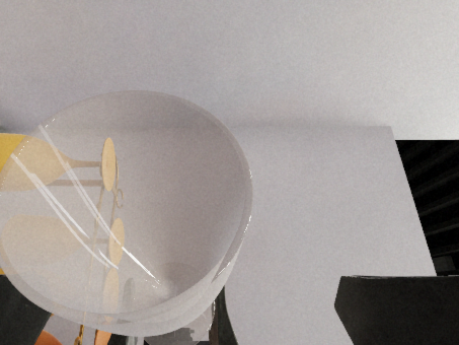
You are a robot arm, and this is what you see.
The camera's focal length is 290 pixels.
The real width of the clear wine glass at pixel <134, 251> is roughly 5.3 centimeters.
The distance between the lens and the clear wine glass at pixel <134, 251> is 14.3 centimeters.
